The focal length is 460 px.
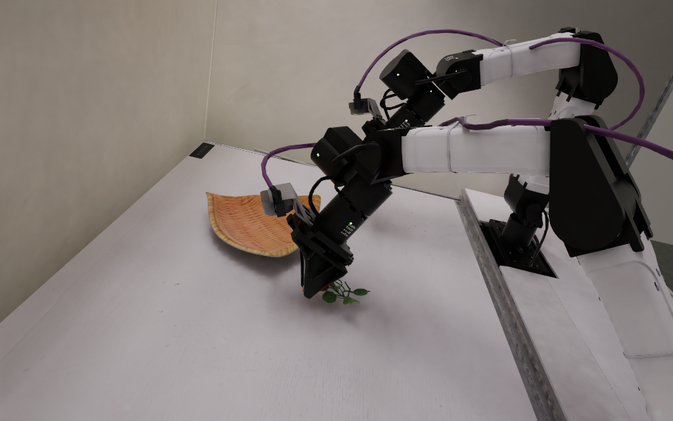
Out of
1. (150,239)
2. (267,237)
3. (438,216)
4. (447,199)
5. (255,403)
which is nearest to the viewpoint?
(255,403)

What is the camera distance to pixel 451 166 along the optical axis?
53.3 cm

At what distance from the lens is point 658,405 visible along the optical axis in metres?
0.433

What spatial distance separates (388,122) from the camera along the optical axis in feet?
2.870

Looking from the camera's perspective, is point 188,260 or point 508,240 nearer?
point 188,260

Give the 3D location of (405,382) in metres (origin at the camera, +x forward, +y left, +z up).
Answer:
(0.617, -0.093, -0.233)

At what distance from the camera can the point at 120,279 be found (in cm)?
67.4

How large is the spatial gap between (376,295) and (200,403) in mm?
349

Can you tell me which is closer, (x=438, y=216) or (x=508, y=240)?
(x=508, y=240)

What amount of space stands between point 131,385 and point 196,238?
0.326m

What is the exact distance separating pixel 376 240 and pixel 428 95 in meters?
0.307

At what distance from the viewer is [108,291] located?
25.46 inches

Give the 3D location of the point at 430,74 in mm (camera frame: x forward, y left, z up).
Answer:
(818, -169, 244)

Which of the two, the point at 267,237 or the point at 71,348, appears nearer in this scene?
the point at 71,348

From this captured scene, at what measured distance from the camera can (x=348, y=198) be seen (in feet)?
2.071

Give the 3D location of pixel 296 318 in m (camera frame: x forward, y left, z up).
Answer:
(0.682, 0.060, -0.162)

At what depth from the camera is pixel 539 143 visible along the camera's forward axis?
17.87 inches

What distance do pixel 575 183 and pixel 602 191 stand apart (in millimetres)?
23

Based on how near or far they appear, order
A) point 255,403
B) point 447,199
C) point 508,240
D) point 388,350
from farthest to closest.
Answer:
point 447,199
point 508,240
point 388,350
point 255,403

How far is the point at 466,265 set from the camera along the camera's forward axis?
93.4 cm

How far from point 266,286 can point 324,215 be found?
0.175m

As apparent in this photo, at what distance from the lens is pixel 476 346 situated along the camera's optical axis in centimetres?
71.6

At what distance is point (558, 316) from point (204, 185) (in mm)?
750
